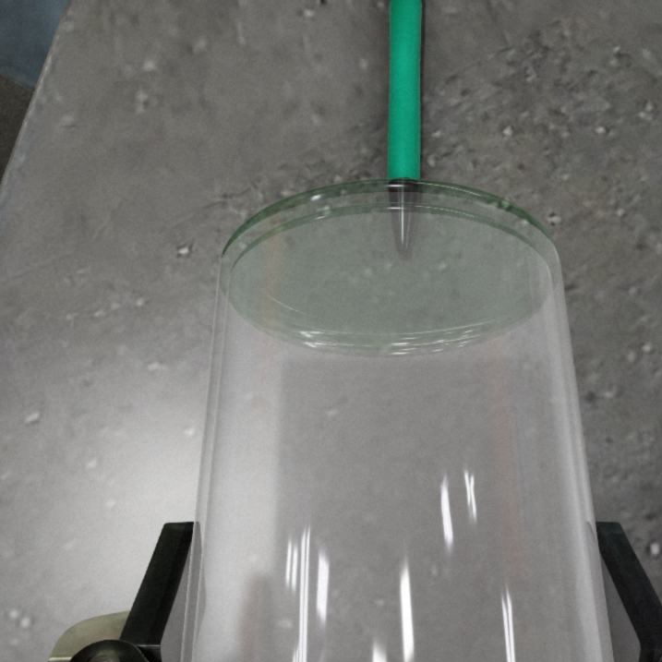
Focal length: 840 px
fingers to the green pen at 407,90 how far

about 0.144 m

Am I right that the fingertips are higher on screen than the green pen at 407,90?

no

